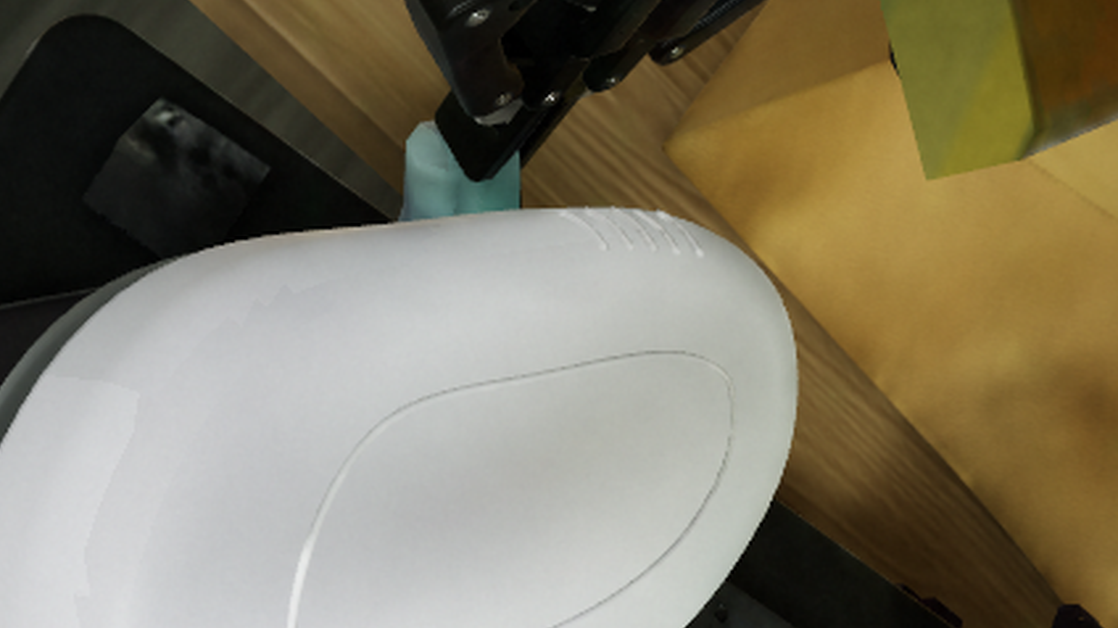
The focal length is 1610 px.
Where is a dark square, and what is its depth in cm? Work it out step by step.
Pixel: (164, 157)
Edge pixels: (115, 145), (233, 224)
Apparent size = sqrt((233 - 115)**2 + (224 - 145)**2) = 142 px
Actual size ~ 4.0 cm
Depth = focal length * actual size / apparent size = 1610 * 4.0 / 142 = 45.4 cm
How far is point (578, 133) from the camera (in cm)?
66.8
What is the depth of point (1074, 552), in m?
0.783
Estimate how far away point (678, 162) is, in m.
0.692
